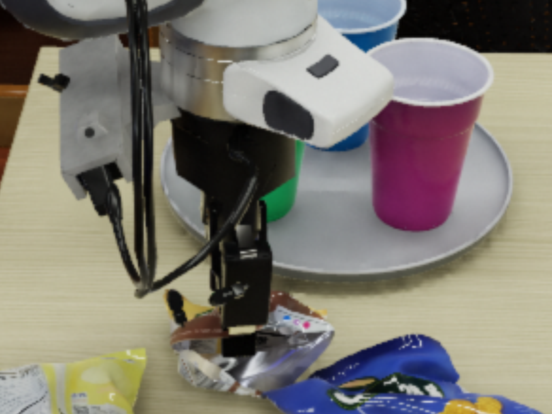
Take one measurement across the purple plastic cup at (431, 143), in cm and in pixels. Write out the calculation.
Real size: about 13.7 cm
Endpoints: (429, 38), (433, 228)
Size in pixels = sqrt((433 - 429)^2 + (228 - 38)^2) = 190 px
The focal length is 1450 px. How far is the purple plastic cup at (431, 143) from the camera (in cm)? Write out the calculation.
Distance from the camera = focal length * real size / size in pixels = 1450 * 13.7 / 190 = 104.6 cm
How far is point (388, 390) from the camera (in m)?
0.862
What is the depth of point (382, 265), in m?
1.021
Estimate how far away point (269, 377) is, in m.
0.911
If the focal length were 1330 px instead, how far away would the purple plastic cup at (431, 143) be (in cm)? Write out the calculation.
Distance from the camera = focal length * real size / size in pixels = 1330 * 13.7 / 190 = 95.9 cm
